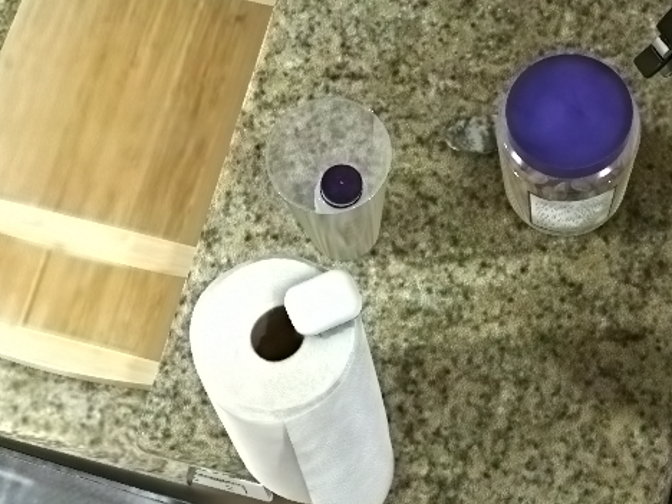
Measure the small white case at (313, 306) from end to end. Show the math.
Actual size ≈ 6.0 cm
Opposite edges: (289, 317), (357, 287)
Apparent size = √((357 - 289)² + (317 - 287)²) = 74 px
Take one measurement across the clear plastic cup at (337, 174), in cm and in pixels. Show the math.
Actual size ≈ 11.0 cm
Opposite edges: (290, 208), (390, 138)
Apparent size = √((390 - 290)² + (208 - 138)²) = 122 px
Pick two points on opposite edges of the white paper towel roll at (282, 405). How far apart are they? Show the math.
Actual size ≈ 13.5 cm
Opposite edges: (228, 432), (373, 360)
Apparent size = √((373 - 228)² + (432 - 360)²) = 162 px
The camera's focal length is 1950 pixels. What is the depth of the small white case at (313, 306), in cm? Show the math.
Depth = focal length × actual size / apparent size = 1950 × 6.0 / 74 = 158.1 cm
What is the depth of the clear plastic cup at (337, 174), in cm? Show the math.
Depth = focal length × actual size / apparent size = 1950 × 11.0 / 122 = 175.8 cm
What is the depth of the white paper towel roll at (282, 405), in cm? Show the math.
Depth = focal length × actual size / apparent size = 1950 × 13.5 / 162 = 162.5 cm
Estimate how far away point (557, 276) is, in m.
1.863
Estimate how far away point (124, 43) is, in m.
2.101
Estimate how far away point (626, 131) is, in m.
1.725
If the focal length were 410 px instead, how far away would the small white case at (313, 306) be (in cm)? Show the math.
Depth = focal length × actual size / apparent size = 410 × 6.0 / 74 = 33.2 cm
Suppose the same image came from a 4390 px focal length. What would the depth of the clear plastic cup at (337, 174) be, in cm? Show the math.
Depth = focal length × actual size / apparent size = 4390 × 11.0 / 122 = 395.8 cm
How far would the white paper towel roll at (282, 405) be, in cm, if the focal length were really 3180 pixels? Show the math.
Depth = focal length × actual size / apparent size = 3180 × 13.5 / 162 = 265.0 cm
